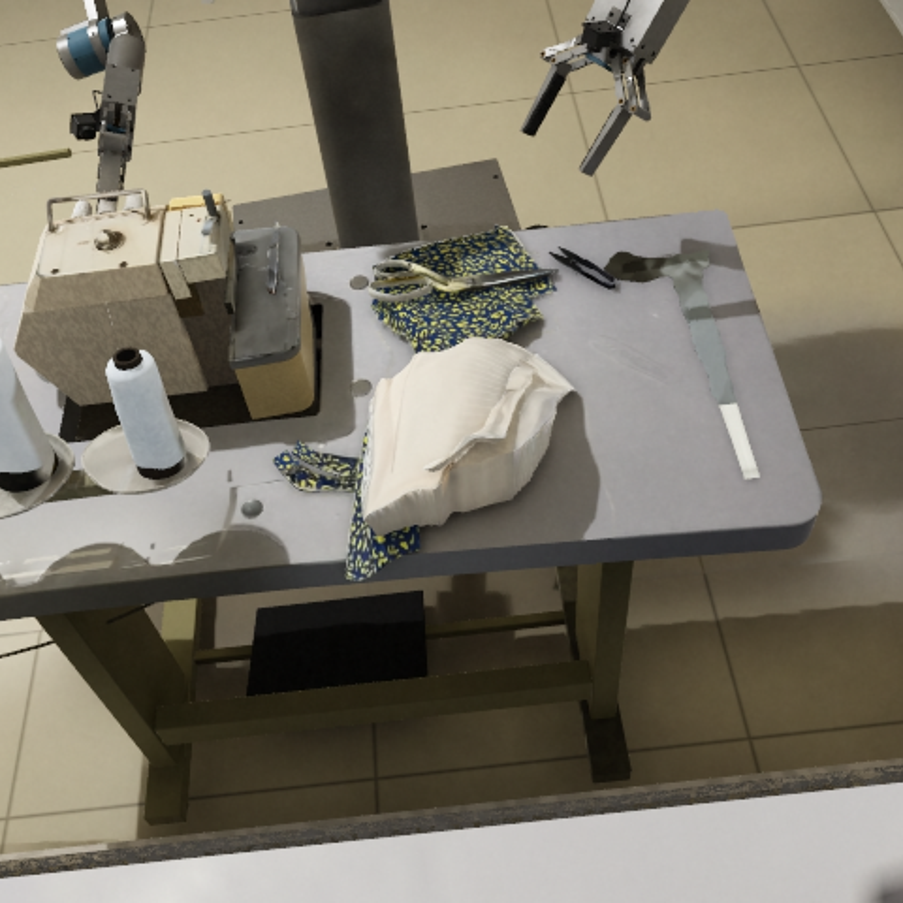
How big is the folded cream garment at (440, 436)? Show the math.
Real size ~ 22.2 cm
Edges: (363, 459), (562, 400)
Size in the image = sqrt((562 - 363)**2 + (459 - 400)**2) = 208 px
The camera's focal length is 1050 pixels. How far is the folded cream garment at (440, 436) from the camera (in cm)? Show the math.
Distance = focal length * real size / size in the image = 1050 * 22.2 / 208 = 112.1 cm
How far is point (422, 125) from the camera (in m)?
2.797
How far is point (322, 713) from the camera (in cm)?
156.6
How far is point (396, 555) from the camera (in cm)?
106.9
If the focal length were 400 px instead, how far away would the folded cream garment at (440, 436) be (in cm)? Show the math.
Distance = focal length * real size / size in the image = 400 * 22.2 / 208 = 42.7 cm
